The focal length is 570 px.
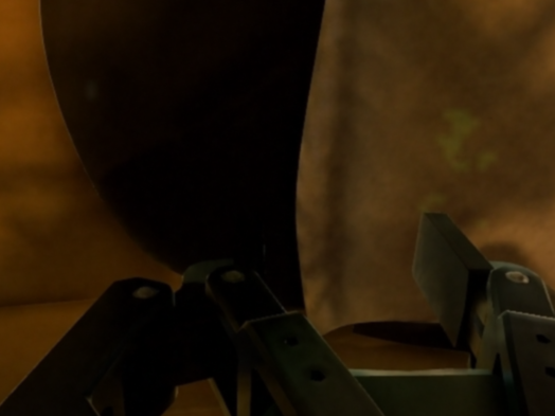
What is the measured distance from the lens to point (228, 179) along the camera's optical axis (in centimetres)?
18.1

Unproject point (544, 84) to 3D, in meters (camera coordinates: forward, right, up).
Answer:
(0.164, 0.075, 0.035)

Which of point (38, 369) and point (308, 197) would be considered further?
point (308, 197)

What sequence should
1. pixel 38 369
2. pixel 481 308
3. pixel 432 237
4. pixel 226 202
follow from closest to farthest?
pixel 38 369 → pixel 481 308 → pixel 432 237 → pixel 226 202

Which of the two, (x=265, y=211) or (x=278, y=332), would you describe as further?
(x=265, y=211)

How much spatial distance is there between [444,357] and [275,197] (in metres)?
0.076

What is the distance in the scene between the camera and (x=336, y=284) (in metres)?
0.183

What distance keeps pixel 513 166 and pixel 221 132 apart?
90mm

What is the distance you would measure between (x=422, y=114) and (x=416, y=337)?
7.4 centimetres

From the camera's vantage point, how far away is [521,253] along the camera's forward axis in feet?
0.619

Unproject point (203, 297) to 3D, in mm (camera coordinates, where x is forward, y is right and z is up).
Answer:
(123, -16, -20)

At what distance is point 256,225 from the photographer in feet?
0.494

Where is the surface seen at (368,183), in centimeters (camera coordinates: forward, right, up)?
(17.0, 2.7, 0.7)

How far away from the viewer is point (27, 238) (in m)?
0.207

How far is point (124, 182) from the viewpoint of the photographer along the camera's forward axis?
177mm

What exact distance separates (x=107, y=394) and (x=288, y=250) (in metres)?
0.102

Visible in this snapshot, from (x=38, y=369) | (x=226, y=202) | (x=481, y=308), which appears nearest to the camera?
(x=38, y=369)

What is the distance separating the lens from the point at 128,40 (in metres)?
0.164

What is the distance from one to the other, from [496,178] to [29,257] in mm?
167

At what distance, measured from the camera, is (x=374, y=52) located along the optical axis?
154 millimetres

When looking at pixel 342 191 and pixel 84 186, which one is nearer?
pixel 342 191

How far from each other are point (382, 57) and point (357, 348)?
95 mm

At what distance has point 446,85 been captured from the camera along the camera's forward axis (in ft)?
0.529
